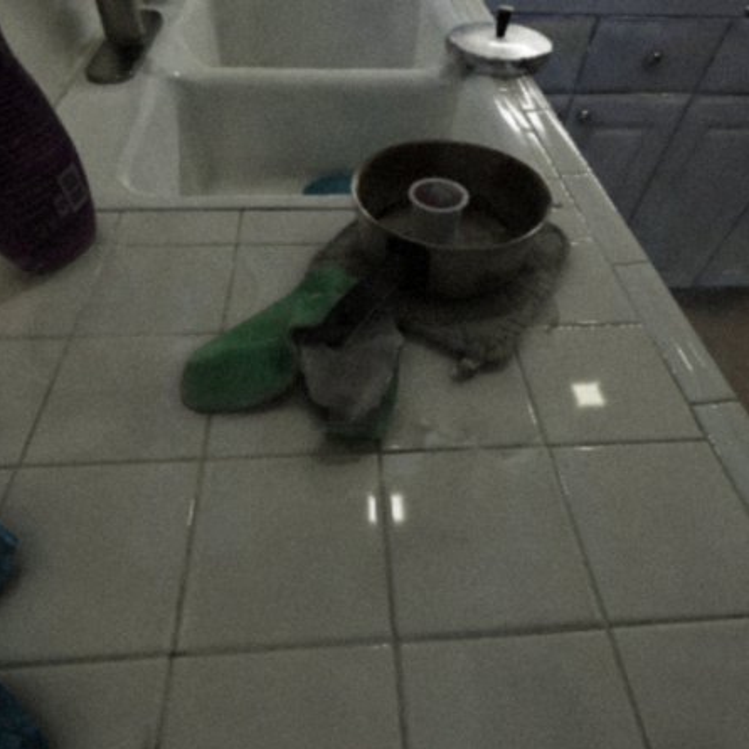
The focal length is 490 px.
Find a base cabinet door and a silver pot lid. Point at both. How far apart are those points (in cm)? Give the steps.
Base cabinet door: at (716, 132), depth: about 129.0 cm
Silver pot lid: at (499, 44), depth: about 69.5 cm
Gap in the image plane: about 74.8 cm
Depth gap = 129.0 - 69.5 = 59.5 cm
Total distance = sqrt(gap in the image plane^2 + depth gap^2) = sqrt(74.8^2 + 59.5^2) = 95.6 cm
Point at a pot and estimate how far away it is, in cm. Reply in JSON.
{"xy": [387, 170], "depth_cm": 43.8}
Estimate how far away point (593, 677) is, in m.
0.246
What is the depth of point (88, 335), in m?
0.373
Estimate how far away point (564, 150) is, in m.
0.571
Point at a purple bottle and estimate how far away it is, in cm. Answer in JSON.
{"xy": [19, 148], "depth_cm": 34.9}
